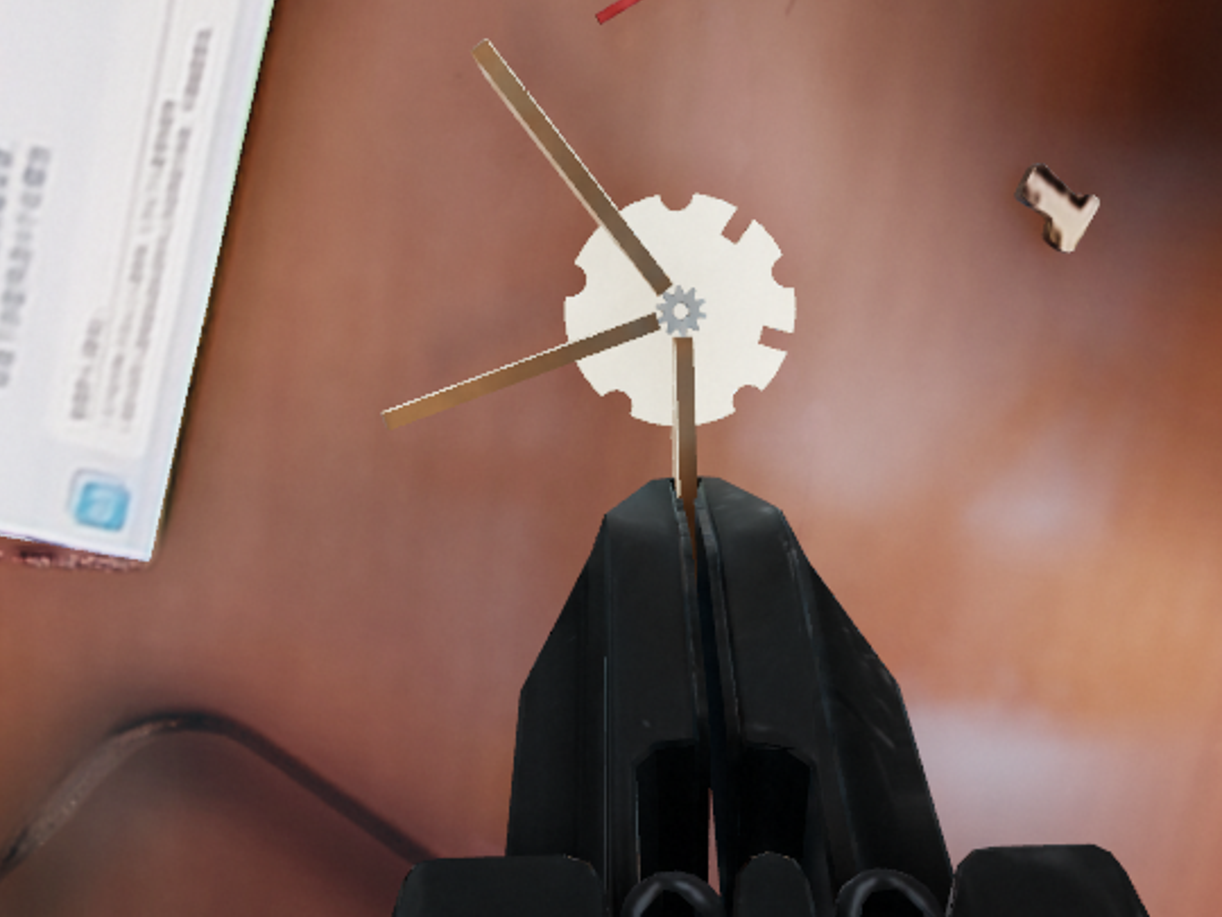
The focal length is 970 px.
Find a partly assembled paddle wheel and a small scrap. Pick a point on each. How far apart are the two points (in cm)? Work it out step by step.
Partly assembled paddle wheel: pixel (646, 343), depth ≈ 12.0 cm
Small scrap: pixel (1048, 202), depth ≈ 13.7 cm
Difference across the image ≈ 6.2 cm
Depth difference = 13.7 - 12.0 = 1.7 cm
Distance = sqrt(difference across the image^2 + depth difference^2) = sqrt(6.2^2 + 1.7^2) = 6.4 cm
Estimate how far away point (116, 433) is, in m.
0.14
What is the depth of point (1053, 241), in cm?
13.8
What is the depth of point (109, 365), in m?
0.14
